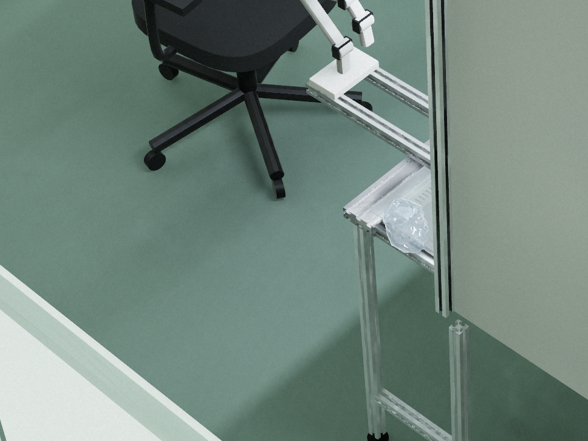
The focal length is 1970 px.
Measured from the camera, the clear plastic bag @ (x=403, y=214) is 4.1 m away.
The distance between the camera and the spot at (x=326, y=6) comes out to 5.1 m.
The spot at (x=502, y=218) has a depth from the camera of 3.7 m.
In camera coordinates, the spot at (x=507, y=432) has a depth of 4.7 m.
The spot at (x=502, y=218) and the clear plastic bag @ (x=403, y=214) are 0.4 m apart.
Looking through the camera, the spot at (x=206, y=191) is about 5.3 m away.
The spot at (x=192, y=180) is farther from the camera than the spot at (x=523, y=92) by 1.9 m.
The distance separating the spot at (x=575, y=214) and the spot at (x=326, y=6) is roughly 1.7 m.
